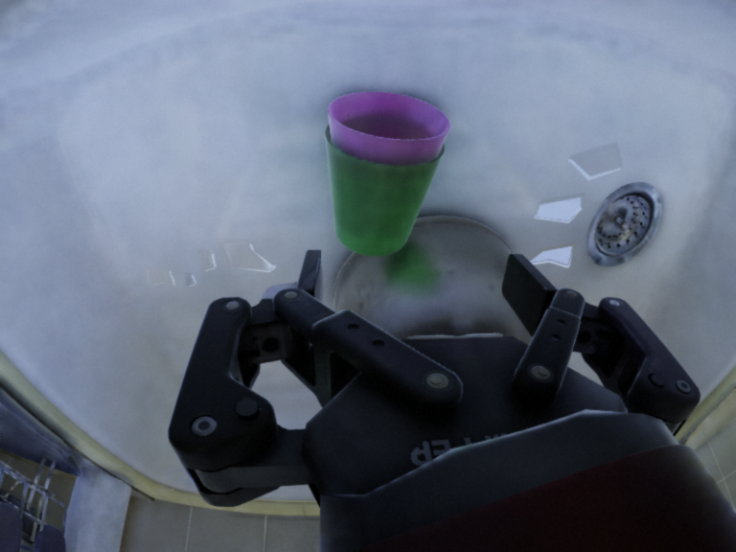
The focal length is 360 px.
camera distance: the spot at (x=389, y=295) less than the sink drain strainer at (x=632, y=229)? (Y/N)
Y
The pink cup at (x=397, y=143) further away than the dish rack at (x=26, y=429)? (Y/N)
N
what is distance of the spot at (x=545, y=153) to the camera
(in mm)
Around 269 mm
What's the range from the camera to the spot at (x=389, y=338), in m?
Around 0.087 m
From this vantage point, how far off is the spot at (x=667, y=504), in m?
Around 0.024 m
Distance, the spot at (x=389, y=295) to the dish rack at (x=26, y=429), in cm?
Around 38.3 cm
